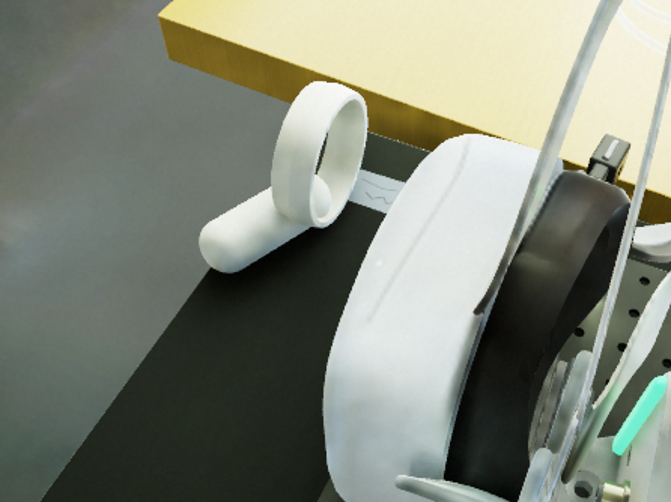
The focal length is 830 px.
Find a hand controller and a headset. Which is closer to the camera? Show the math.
Hand controller: pixel (265, 229), depth ≈ 46.8 cm
Headset: pixel (400, 400), depth ≈ 30.1 cm
Comparison: 30.1 < 46.8
Closer to the camera: headset
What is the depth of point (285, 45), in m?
0.606
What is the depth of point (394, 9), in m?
0.637
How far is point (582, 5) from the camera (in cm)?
65.4
